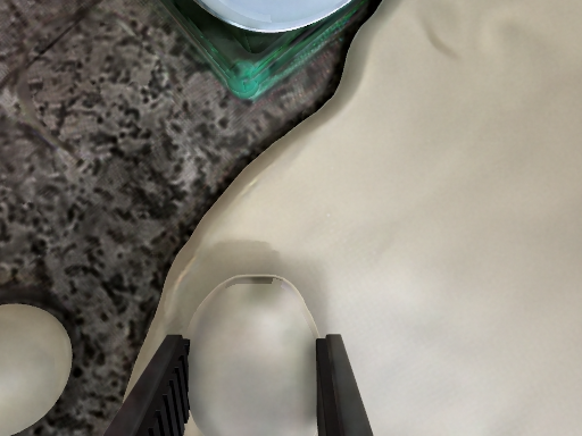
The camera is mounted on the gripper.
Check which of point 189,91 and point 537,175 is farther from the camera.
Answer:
Point 189,91.
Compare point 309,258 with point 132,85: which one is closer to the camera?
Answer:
Point 309,258.
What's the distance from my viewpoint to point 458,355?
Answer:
0.127 metres.
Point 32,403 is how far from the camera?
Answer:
0.129 metres.
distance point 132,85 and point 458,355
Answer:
0.189 metres.
